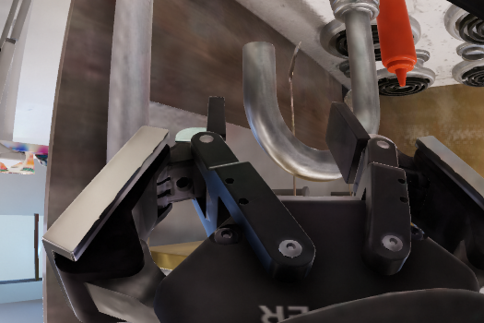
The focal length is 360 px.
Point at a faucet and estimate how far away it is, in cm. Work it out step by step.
Location: (291, 157)
Edges: (242, 50), (312, 181)
Span in the image = √((312 - 242)² + (181 - 50)²) = 149 px
Real span ≈ 8.4 cm
Distance = focal length · real span / span in the image = 360 · 8.4 / 149 = 20.3 cm
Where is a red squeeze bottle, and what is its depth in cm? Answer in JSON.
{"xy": [391, 28], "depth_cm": 28.2}
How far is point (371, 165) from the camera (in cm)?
10.1
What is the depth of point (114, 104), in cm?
19.9
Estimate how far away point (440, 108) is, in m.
0.570
